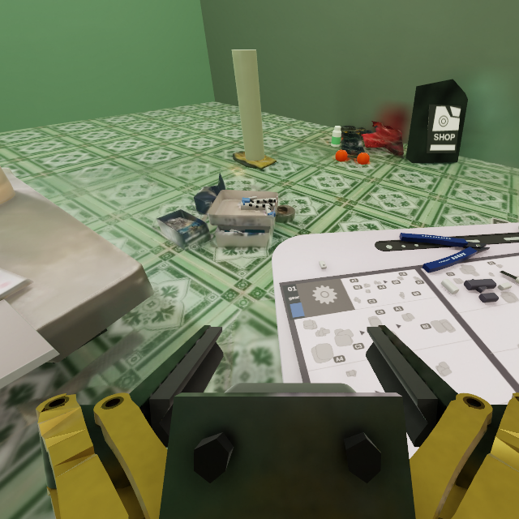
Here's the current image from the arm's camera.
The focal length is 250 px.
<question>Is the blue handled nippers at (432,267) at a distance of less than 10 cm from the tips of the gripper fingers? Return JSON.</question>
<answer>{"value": false}</answer>
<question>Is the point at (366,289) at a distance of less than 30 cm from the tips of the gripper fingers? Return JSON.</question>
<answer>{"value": true}</answer>
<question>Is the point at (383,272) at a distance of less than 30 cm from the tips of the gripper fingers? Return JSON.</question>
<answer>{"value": true}</answer>
